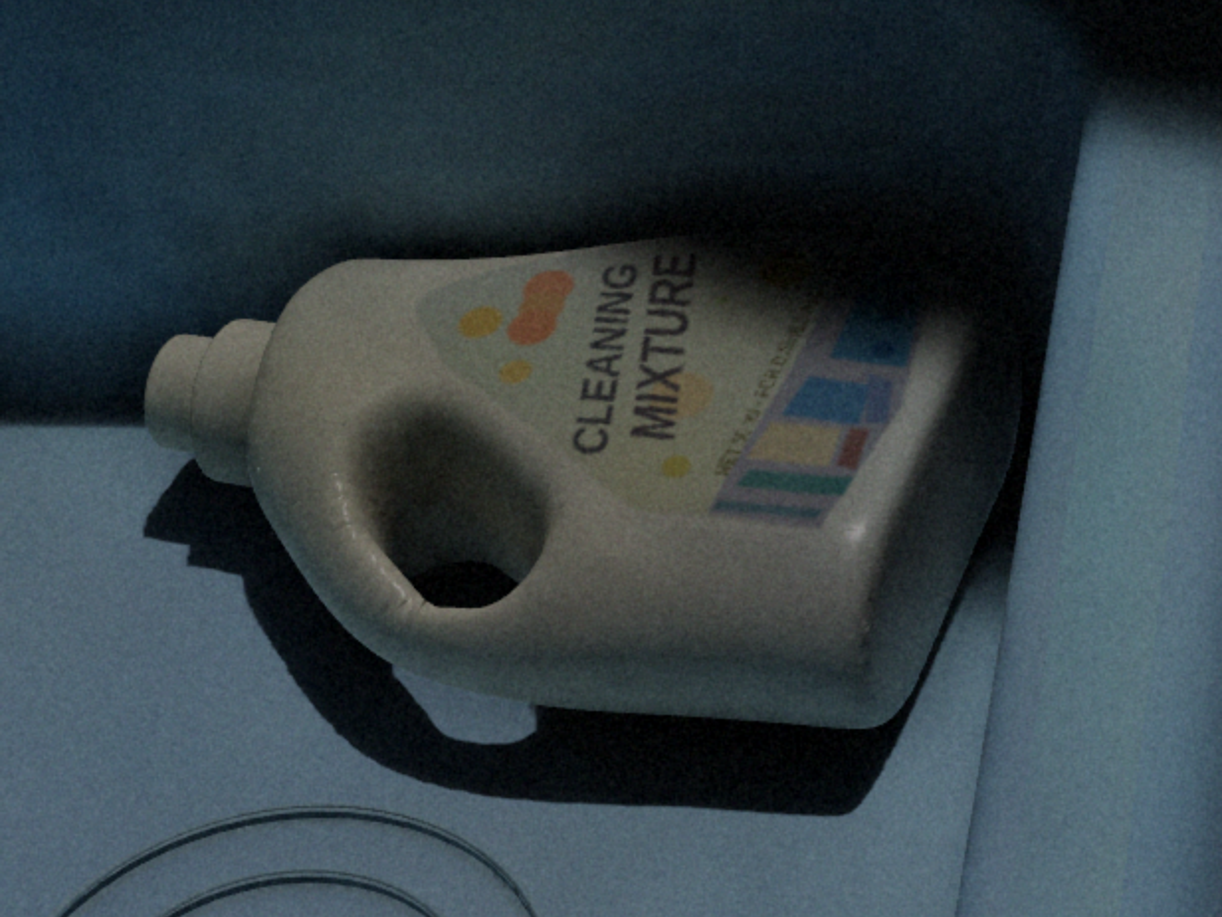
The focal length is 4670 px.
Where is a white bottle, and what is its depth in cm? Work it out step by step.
Pixel: (779, 440)
Edge pixels: (148, 432), (997, 493)
Size in the image = sqrt((997 - 148)^2 + (493 - 432)^2) = 851 px
Physical size ≈ 9.9 cm
Depth = focal length * physical size / size in the image = 4670 * 9.9 / 851 = 54.3 cm
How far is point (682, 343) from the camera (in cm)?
51.9
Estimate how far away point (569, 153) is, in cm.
54.0
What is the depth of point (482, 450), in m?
0.52
